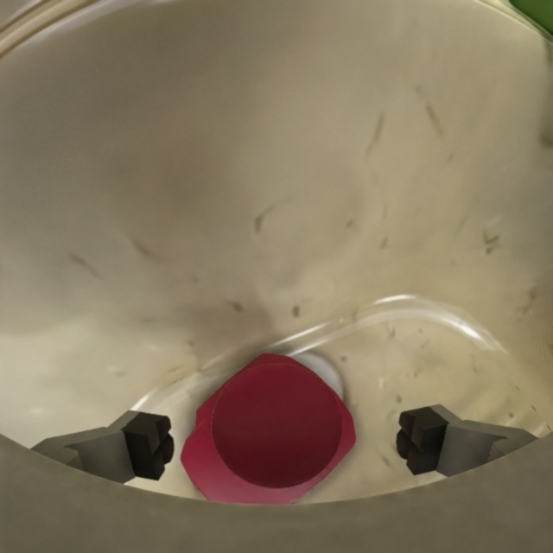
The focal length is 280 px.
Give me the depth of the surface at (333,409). about 9 centimeters
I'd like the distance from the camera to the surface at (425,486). about 3 centimeters
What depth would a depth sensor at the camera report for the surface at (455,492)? about 3 centimeters
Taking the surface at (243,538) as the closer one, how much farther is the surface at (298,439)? about 6 centimeters
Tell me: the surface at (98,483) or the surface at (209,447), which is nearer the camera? the surface at (98,483)
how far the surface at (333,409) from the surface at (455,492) about 7 centimeters
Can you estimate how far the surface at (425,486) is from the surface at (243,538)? about 3 centimeters
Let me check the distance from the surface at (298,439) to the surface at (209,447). about 11 centimeters
